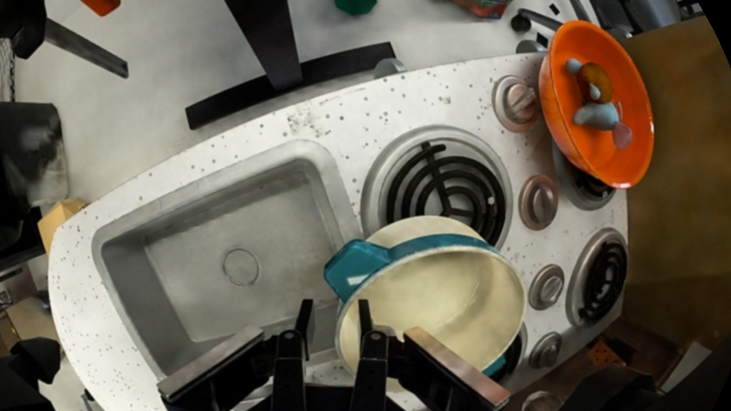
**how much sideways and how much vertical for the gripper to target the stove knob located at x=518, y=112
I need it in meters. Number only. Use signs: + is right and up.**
0.152, 0.140

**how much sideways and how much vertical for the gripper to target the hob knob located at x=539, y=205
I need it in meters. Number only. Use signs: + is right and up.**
0.182, 0.060

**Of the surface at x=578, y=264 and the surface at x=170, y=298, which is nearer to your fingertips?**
surface at x=170, y=298

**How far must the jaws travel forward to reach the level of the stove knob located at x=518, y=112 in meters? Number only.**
0.056

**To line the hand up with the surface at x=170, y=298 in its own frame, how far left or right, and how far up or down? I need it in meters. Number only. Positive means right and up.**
-0.198, -0.057

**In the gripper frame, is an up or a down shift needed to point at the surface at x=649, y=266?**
down

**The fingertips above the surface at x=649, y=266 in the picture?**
no

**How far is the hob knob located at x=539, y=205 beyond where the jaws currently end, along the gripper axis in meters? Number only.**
0.057

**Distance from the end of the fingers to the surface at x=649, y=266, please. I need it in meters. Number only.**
0.411

